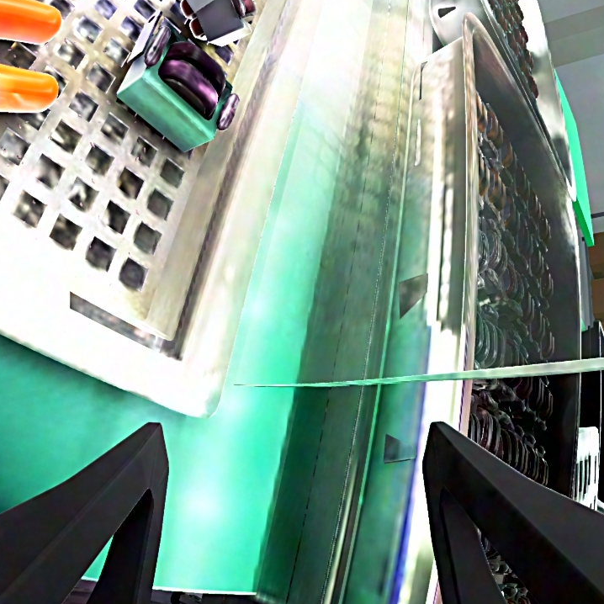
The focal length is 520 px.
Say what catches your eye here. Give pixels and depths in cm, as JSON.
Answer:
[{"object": "boxy component", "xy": [186, 74], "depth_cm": 19.1}]

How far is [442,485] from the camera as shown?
9.5 cm

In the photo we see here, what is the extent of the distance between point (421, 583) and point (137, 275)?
0.179m

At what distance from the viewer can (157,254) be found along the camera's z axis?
215 millimetres

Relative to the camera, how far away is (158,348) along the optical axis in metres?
0.216

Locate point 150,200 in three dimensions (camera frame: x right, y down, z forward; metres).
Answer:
(-0.067, -0.044, 0.219)

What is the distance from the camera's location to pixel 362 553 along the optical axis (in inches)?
8.85

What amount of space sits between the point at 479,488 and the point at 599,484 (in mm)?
1340

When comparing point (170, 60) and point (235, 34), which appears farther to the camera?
point (235, 34)

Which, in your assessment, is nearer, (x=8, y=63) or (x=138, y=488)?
(x=138, y=488)

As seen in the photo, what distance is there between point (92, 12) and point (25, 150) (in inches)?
2.99

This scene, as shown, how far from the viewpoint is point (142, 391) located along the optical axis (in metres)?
0.184

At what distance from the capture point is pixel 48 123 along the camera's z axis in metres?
0.177

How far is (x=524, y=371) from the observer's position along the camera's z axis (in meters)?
0.126

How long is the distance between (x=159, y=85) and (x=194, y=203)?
59 mm

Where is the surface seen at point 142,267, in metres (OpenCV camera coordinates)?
(-0.068, -0.014, 0.213)

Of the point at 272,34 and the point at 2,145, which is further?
the point at 272,34

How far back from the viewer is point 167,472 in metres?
0.109
